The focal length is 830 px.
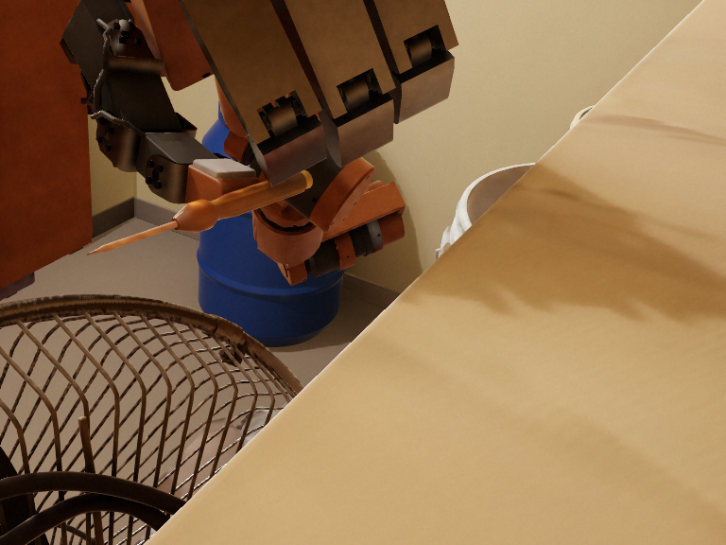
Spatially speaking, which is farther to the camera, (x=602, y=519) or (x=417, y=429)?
(x=417, y=429)

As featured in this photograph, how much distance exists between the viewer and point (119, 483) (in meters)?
0.28

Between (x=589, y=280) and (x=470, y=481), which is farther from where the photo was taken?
(x=589, y=280)

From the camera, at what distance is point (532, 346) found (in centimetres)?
27.8

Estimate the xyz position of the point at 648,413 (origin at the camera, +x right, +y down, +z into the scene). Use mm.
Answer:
(87, 43, 254)

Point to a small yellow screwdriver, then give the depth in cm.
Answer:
(201, 210), 35.8 cm

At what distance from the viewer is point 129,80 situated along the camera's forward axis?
44.2cm

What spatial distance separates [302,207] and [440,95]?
265 mm

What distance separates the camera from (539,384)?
26.0 cm

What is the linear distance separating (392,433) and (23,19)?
0.58 meters

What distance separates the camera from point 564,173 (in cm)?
42.2

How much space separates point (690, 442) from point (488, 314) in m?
0.08

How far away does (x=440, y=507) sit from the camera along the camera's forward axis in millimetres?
209

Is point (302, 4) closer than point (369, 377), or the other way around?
point (369, 377)

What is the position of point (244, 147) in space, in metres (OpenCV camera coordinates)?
(-0.092, -0.097, 0.642)

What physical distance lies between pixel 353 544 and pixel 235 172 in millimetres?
231

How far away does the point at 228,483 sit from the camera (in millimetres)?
207

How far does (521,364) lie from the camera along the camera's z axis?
26.8 cm
